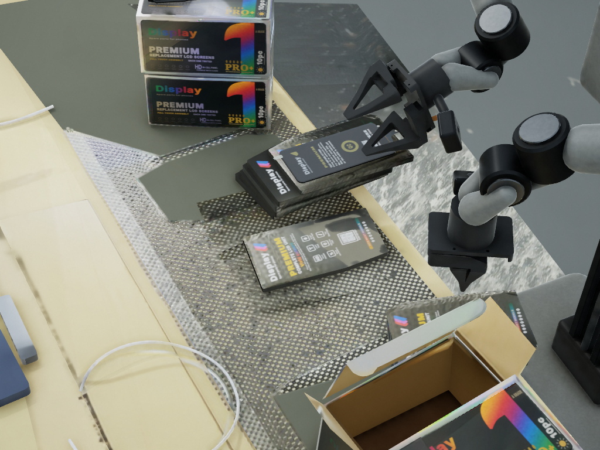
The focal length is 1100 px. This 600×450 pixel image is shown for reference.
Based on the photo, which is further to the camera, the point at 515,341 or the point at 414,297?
the point at 414,297

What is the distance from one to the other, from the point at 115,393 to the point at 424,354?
0.383 metres

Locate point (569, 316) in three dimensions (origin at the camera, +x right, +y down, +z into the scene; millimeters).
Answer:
(520, 177, 2116)

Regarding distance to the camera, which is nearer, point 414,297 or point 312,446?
point 312,446

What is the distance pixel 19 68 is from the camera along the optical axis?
178.1 cm

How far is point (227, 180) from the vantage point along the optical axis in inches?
63.60

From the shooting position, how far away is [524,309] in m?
2.233

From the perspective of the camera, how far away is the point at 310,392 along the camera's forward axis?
136.1 cm

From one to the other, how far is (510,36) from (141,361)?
651 mm

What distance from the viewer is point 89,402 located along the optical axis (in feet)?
4.405

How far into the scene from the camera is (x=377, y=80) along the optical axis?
58.09 inches

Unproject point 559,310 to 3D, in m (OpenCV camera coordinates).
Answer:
(0.527, 0.174, 2.232)

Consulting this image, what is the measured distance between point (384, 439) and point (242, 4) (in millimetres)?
651

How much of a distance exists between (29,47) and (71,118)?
0.200 metres

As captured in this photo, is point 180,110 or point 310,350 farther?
point 180,110

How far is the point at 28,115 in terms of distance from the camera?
1692 mm

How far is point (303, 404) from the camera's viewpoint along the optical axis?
1349 millimetres
